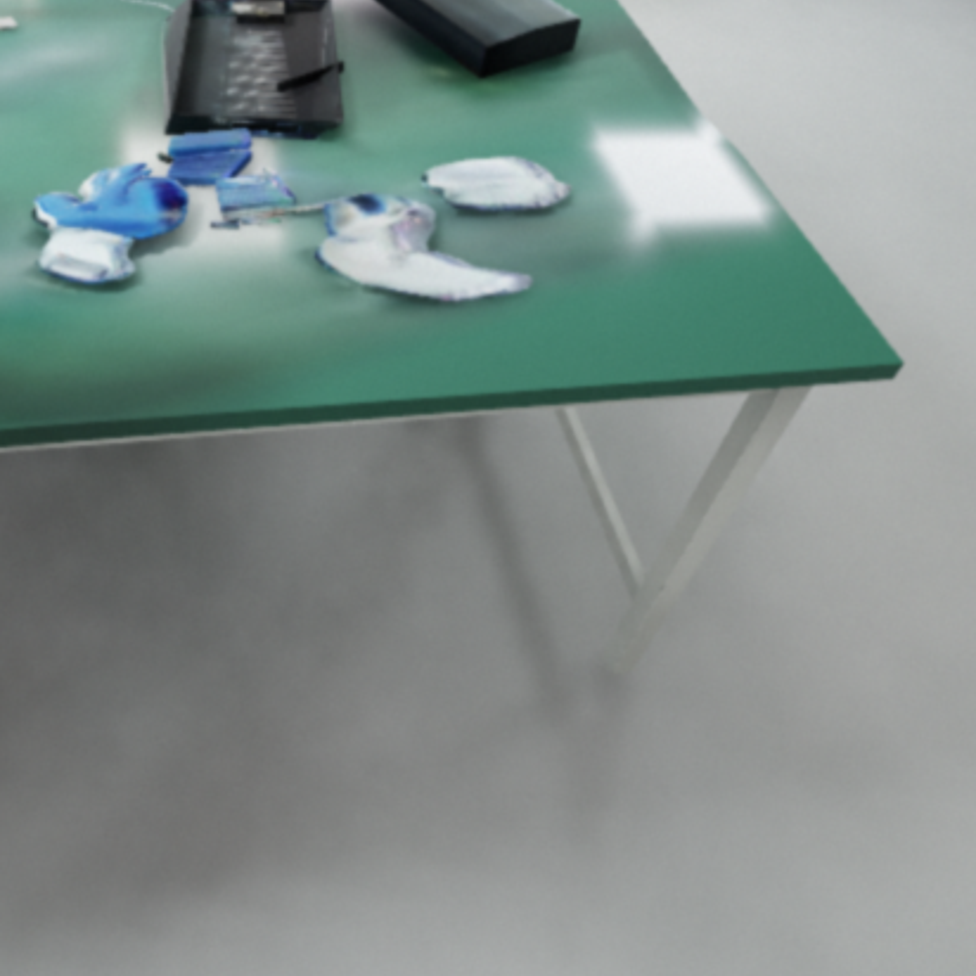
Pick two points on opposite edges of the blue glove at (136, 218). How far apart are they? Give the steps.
Actual size: about 14.8 cm
Opposite edges: (49, 238), (186, 208)
Size in pixels = sqrt((186 - 49)^2 + (238 - 208)^2) = 140 px
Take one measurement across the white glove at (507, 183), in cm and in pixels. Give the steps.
Actual size: about 17.9 cm
Opposite edges: (422, 183), (563, 183)
Size in pixels = 563 - 422 = 141 px
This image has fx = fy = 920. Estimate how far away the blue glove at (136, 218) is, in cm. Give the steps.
Distance = focal length * actual size / size in pixels = 920 * 14.8 / 140 = 97.3 cm
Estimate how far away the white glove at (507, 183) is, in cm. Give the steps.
Distance = focal length * actual size / size in pixels = 920 * 17.9 / 141 = 116.8 cm
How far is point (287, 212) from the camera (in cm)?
106.4
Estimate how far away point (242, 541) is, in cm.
163.7
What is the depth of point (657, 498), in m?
1.798
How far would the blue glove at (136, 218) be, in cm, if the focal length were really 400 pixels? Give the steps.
Distance = focal length * actual size / size in pixels = 400 * 14.8 / 140 = 42.3 cm
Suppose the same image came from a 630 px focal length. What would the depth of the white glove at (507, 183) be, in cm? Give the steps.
Distance = focal length * actual size / size in pixels = 630 * 17.9 / 141 = 80.0 cm
